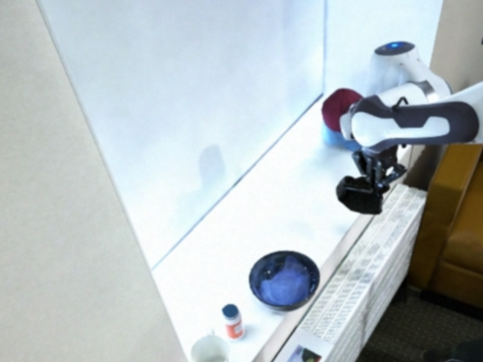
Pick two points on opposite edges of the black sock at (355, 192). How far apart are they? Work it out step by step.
True size ≈ 12.2 cm
Edge pixels: (336, 186), (382, 201)
Size in the image = √((382 − 336)² + (201 − 186)²) = 48 px
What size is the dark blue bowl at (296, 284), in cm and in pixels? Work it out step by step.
True size ≈ 18.4 cm
Edge pixels: (249, 281), (319, 281)
Size in the image = 319 − 249 = 70 px
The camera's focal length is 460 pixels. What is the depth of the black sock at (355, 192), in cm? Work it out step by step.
Depth = focal length × true size ÷ size in the image = 460 × 12.2 ÷ 48 = 116.9 cm
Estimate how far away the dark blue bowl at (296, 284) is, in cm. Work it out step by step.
Depth = focal length × true size ÷ size in the image = 460 × 18.4 ÷ 70 = 120.9 cm
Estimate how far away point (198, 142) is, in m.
1.245
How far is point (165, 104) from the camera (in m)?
1.089
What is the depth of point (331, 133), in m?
1.606
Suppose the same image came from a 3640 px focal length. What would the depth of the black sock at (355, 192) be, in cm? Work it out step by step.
Depth = focal length × true size ÷ size in the image = 3640 × 12.2 ÷ 48 = 925.2 cm
